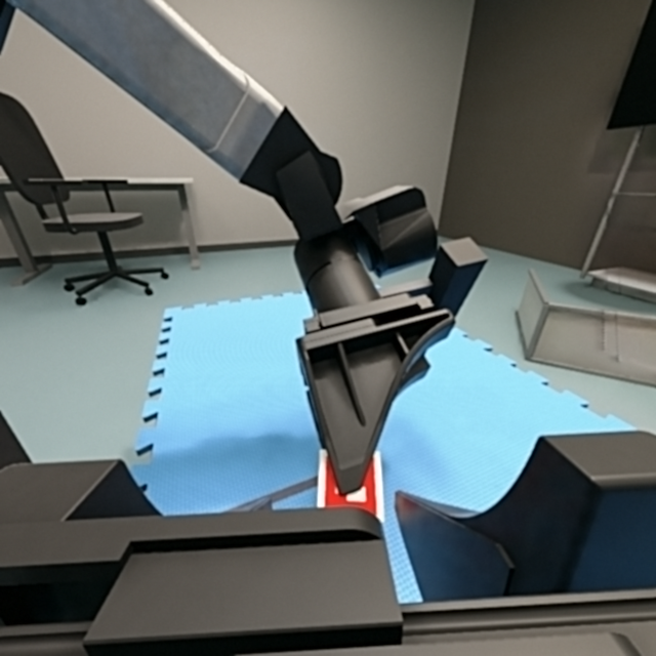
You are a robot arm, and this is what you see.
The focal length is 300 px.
Q: Quick one: depth of the spot at (271, 138)?
A: 19.7 cm.
Q: Determine the additional camera distance of the spot at (350, 387) over the spot at (569, 536).
A: 12.7 cm.
Q: How far is the spot at (271, 138) from the spot at (286, 486)?
A: 30.7 cm.
Q: Roughly how far is the spot at (207, 116) from the spot at (86, 518) in the actual scene?
A: 22.6 cm.
Q: The spot at (86, 518) and the spot at (286, 486): which of them is farther from the lens?
A: The spot at (286, 486).
Q: What's the distance from my viewpoint to the spot at (207, 116)?
A: 19.2 cm.
